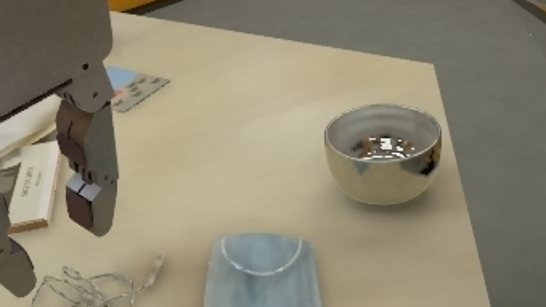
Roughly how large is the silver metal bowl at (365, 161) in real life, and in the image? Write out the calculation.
Physical size ≈ 10.4 cm
Opposite edges: (326, 154), (439, 154)
Size in the image = 439 - 326 = 113 px
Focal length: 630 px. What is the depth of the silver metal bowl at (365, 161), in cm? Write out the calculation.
Distance = focal length × physical size / size in the image = 630 × 10.4 / 113 = 58.0 cm
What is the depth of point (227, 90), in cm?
87.3
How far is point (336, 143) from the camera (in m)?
0.643
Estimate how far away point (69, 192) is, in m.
0.530
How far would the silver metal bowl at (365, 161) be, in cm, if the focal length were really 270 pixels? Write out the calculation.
Distance = focal length × physical size / size in the image = 270 × 10.4 / 113 = 24.8 cm
